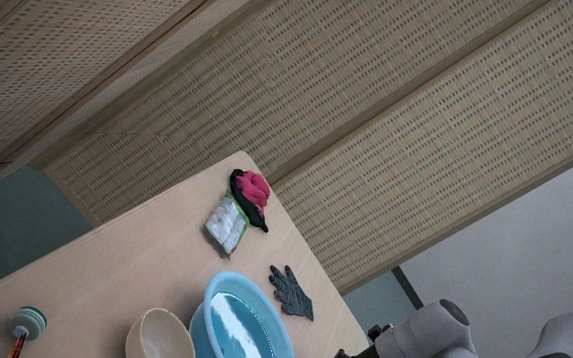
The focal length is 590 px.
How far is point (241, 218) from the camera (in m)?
1.389
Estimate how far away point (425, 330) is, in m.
1.145
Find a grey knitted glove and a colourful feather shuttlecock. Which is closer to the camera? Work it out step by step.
Grey knitted glove: pixel (303, 306), depth: about 147.0 cm
Colourful feather shuttlecock: pixel (21, 328), depth: about 71.2 cm
Comparison: 71.2 < 147.0
Closer: colourful feather shuttlecock
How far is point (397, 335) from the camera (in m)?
1.177
